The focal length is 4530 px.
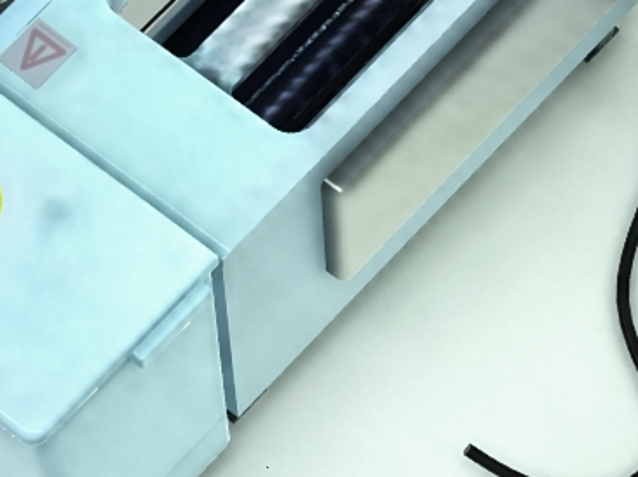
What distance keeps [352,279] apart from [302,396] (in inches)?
2.82

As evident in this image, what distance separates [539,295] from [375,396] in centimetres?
10.4

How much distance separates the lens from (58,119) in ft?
7.225

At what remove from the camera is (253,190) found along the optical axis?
2177 mm

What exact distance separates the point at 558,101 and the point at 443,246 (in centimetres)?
10.7

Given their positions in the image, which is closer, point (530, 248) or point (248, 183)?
point (248, 183)

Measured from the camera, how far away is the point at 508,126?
93.45 inches

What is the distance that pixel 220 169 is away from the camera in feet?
7.165

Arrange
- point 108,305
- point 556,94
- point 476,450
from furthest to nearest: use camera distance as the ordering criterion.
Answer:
point 556,94, point 476,450, point 108,305

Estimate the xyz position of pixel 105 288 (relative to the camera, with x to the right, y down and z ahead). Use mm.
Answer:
(-101, 24, 2150)

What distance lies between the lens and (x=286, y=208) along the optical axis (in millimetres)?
2188

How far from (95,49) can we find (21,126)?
0.057 m

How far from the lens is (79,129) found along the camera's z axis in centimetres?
219.9

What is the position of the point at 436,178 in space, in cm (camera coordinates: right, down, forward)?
(6.0, -3.0, 229.4)

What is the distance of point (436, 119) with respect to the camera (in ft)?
7.355

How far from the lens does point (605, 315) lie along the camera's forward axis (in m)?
2.368

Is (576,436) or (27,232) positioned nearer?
(27,232)
